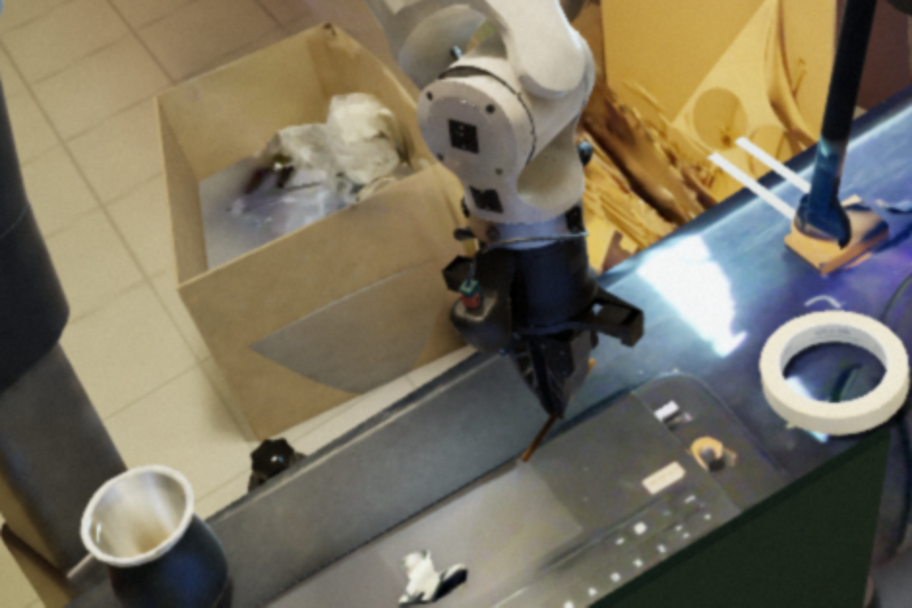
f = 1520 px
the white tape roll at pixel <849, 322>_width - 10cm
camera-to-black cup at pixel <157, 506> distance - 111cm
